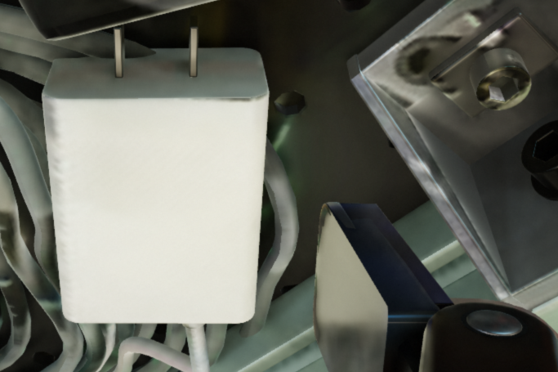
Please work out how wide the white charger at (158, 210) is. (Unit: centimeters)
~3.7 cm
